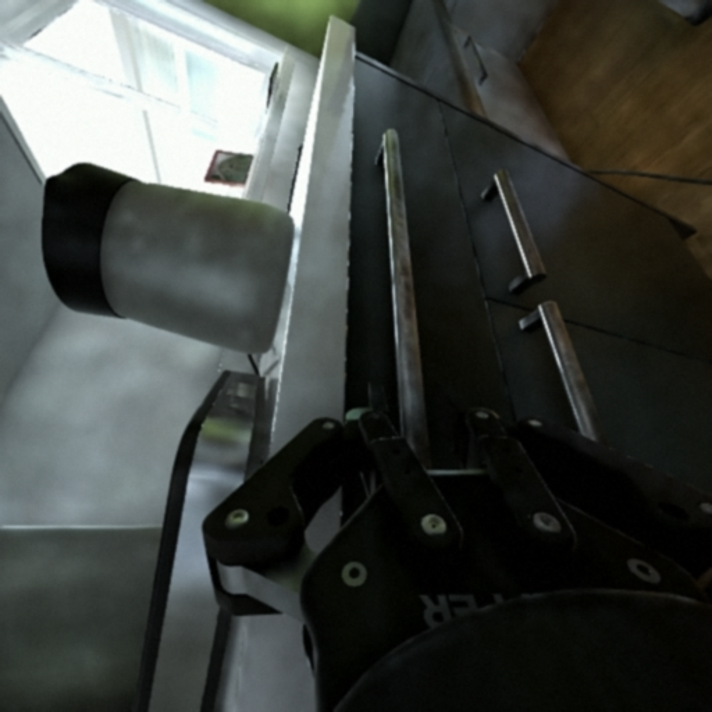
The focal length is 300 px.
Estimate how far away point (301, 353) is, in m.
0.176
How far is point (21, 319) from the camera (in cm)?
63.0
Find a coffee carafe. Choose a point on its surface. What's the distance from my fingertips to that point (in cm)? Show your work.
Where the fingertips would meet: pixel (408, 398), depth ≈ 16.8 cm
Coffee carafe: pixel (96, 267), depth ≈ 23.0 cm
Forward = object depth - fingertip depth = 23.0 - 16.8 = 6.2 cm
Right of the fingertips ≈ -23.0 cm
Down from the fingertips ≈ -9.2 cm
Distance = sqrt(forward^2 + right^2 + down^2) = sqrt(6.2^2 + (-23.0)^2 + (-9.2)^2) = 25.5 cm
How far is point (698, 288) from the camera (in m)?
0.540
